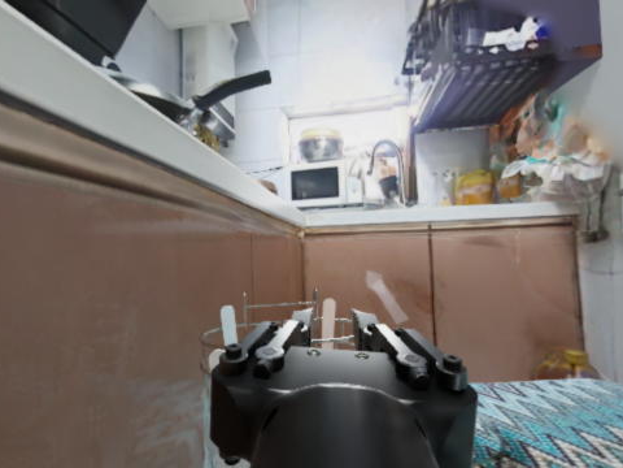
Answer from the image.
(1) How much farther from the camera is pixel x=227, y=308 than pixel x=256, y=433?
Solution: 21.2 centimetres behind.
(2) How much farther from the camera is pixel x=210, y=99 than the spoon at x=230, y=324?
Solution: 36.0 centimetres behind.
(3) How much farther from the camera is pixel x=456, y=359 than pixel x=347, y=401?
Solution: 3.2 centimetres behind.
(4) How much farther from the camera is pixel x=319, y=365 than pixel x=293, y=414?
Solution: 4.3 centimetres behind.
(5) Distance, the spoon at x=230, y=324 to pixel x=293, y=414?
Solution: Around 23.9 centimetres, point to point.
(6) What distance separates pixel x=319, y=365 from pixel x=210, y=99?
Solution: I'd say 67.3 centimetres.
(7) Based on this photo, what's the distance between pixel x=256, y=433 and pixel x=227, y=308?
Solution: 22.2 centimetres
